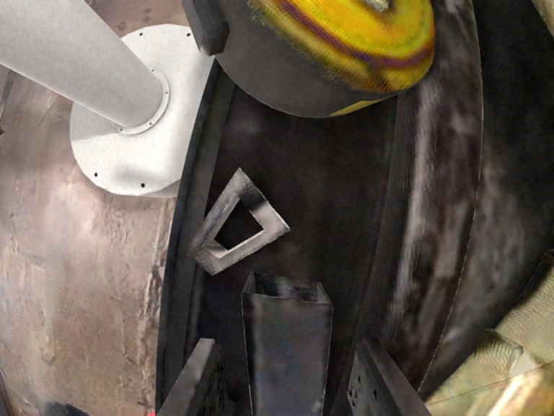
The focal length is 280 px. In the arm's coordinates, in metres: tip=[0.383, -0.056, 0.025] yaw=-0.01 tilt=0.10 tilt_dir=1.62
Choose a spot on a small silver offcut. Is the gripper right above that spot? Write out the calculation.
Small silver offcut: at (205, 245)
Going straight down, the gripper lands at: (288, 366)
Error right in the image ≈ -0.026 m
Error up in the image ≈ 0.036 m
Image right, in the arm's axes = (cos(yaw), sin(yaw)) = (cos(-0.01), sin(-0.01)) = (1.000, -0.010)
Image up, in the arm's axes = (-sin(yaw), cos(yaw)) = (0.010, 1.000)
Move = error right * image right + error up * image up = -0.026 * (1.000, -0.010) + 0.036 * (0.010, 1.000) = (-0.026, 0.036) m
Target = tip + move = (0.383, -0.056) + (-0.026, 0.036) = (0.357, -0.020) m
Length of the move = sqrt((-0.026)^2 + 0.036^2) = 0.044 m
Lined up (within 0.02 m)? 0.044 >= 0.02, so no
